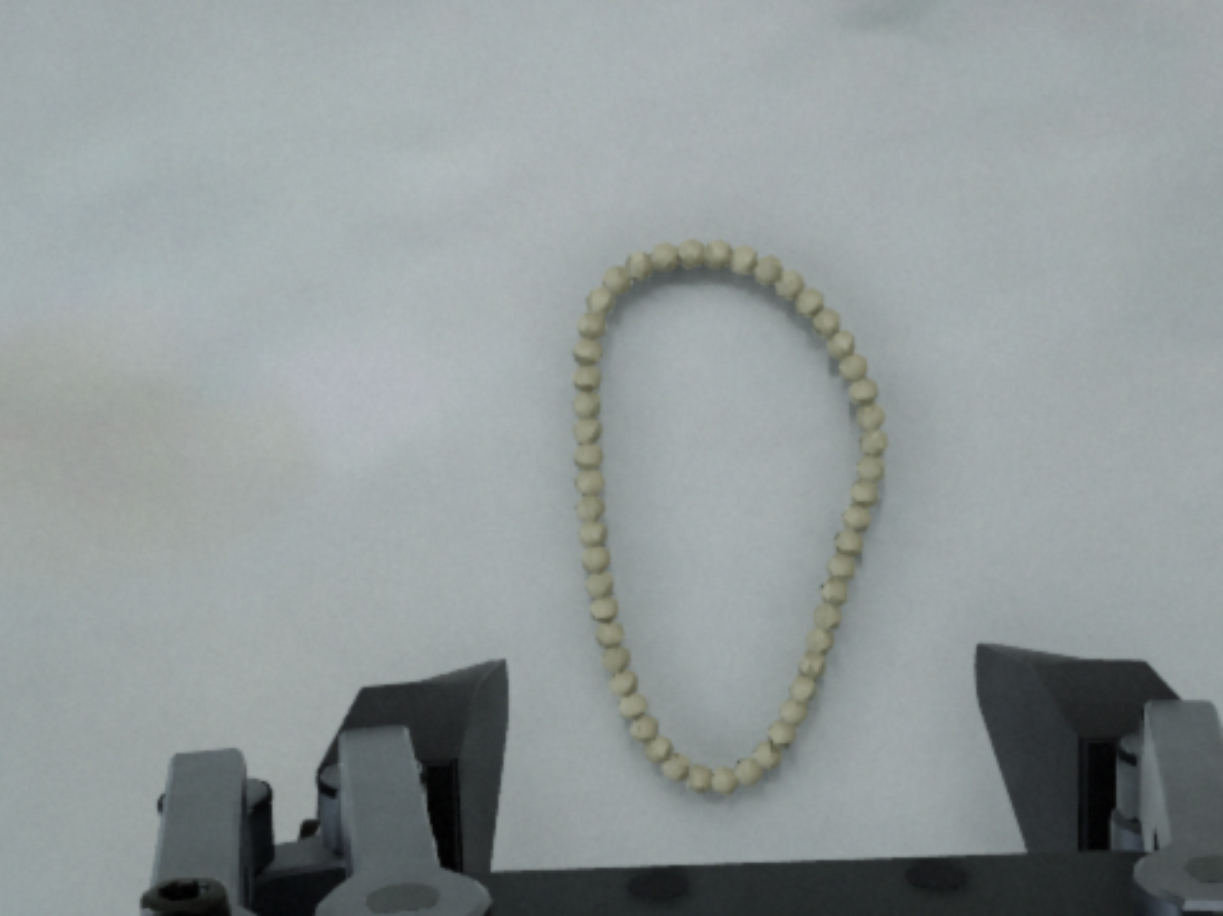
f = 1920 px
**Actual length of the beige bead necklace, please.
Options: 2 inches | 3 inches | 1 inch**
3 inches

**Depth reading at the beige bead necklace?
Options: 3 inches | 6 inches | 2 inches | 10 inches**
10 inches

